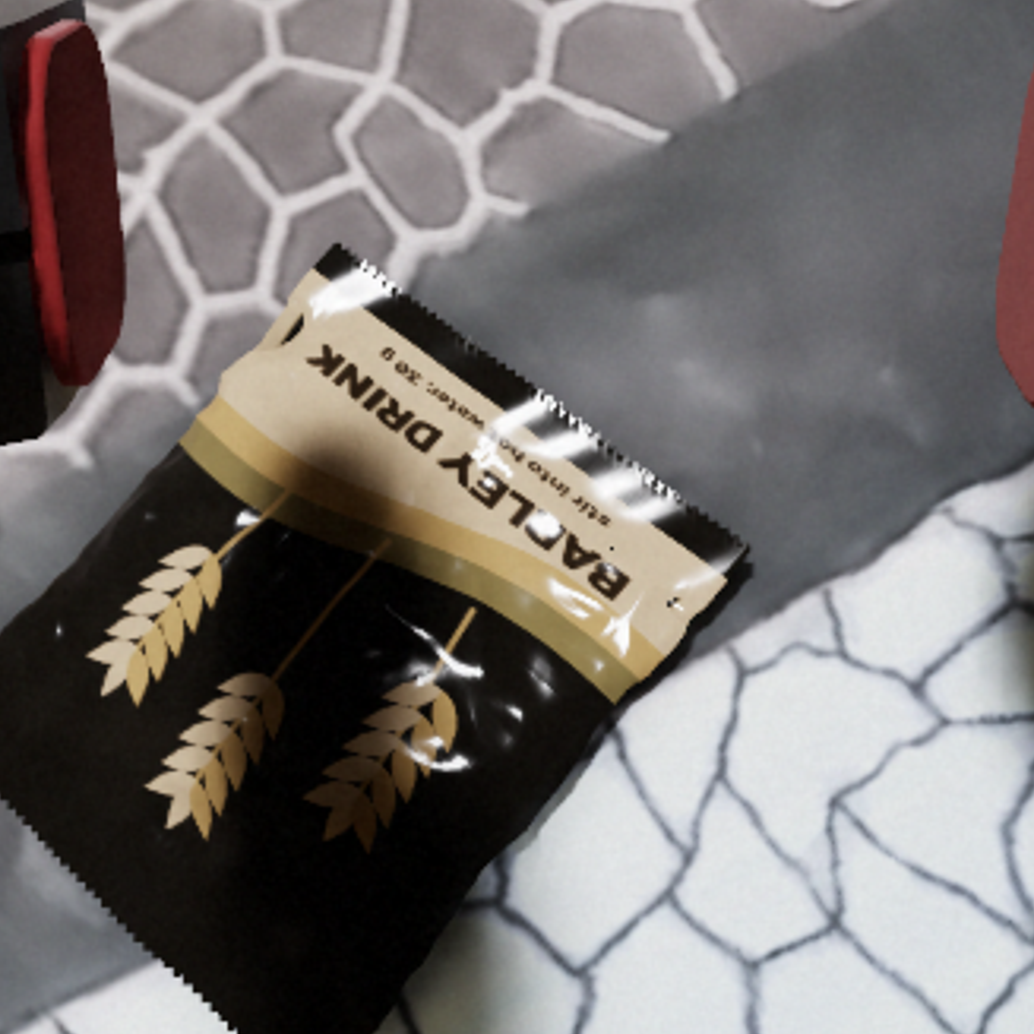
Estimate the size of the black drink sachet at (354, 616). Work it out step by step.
Actual size ≈ 12.1 cm
Endpoints: (117, 921), (534, 386)
Apparent size = √((534 - 117)² + (921 - 386)²) = 678 px
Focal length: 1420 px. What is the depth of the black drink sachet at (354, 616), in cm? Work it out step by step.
Depth = focal length · actual size / apparent size = 1420 · 12.1 / 678 = 25.3 cm
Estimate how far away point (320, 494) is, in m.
0.26
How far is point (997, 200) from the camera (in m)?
0.27
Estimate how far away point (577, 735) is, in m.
0.24
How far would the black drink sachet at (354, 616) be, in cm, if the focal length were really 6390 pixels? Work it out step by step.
Depth = focal length · actual size / apparent size = 6390 · 12.1 / 678 = 114.0 cm
